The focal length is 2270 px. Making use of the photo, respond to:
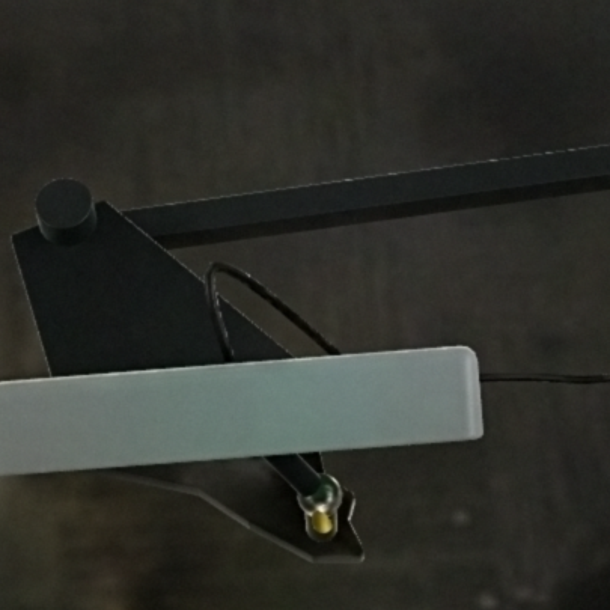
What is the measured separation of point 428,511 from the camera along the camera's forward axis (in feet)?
6.641

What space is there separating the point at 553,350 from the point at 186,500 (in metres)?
0.365

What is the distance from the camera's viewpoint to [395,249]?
214.0 centimetres

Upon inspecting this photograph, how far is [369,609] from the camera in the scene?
6.515ft

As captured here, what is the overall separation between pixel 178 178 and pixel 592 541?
52.9 centimetres

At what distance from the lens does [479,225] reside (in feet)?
7.050

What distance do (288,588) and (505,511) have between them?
205mm

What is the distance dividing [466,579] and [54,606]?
0.361 meters

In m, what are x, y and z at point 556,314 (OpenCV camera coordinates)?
(0.234, 0.008, 2.106)

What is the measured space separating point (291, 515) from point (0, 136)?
54.06 inches

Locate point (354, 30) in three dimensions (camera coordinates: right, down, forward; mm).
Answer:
(49, -271, 2248)

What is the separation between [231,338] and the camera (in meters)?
0.920

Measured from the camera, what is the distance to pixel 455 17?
88.65 inches

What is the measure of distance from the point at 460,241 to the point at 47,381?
137.1cm

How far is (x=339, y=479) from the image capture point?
204.0 cm

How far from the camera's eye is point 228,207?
3.139ft

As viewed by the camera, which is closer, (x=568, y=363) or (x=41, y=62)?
(x=568, y=363)

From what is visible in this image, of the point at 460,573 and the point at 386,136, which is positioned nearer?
the point at 460,573

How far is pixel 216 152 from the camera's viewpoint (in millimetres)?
2191

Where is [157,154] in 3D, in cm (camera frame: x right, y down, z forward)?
(-14.2, -14.5, 219.2)
